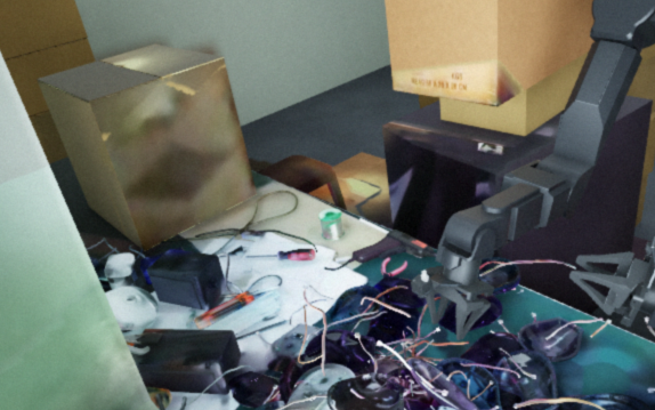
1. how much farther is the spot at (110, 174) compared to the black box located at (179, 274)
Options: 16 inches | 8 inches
8 inches
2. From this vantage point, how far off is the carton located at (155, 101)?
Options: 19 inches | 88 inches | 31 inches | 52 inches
52 inches
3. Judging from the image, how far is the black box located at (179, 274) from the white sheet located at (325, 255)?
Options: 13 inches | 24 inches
13 inches
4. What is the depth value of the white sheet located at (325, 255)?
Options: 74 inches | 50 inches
50 inches
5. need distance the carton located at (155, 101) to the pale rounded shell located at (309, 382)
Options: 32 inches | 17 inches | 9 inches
32 inches
